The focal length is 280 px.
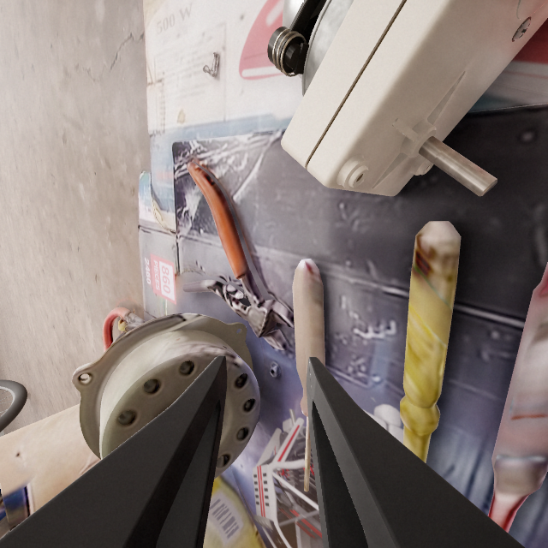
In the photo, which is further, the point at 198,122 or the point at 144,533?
the point at 198,122

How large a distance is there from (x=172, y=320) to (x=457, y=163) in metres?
0.142

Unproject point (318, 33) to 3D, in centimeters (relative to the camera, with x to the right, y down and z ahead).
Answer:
(1.2, -6.2, 7.3)

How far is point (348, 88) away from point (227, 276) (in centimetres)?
14.3

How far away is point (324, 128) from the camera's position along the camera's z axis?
0.226ft

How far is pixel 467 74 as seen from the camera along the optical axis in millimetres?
74

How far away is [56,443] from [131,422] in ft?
0.784

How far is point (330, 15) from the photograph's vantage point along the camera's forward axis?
7.0 cm

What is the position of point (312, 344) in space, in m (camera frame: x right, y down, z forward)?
(0.019, 0.035, 0.140)

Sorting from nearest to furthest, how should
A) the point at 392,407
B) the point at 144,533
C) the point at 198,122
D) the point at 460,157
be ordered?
the point at 144,533
the point at 460,157
the point at 392,407
the point at 198,122

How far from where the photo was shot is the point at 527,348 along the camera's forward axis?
86 mm

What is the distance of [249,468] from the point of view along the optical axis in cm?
21.4

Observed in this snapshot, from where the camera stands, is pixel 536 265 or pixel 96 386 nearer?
pixel 536 265

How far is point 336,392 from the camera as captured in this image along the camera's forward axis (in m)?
0.078

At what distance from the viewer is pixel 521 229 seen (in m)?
0.090

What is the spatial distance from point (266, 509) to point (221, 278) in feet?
0.564

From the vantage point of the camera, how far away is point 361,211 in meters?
0.123
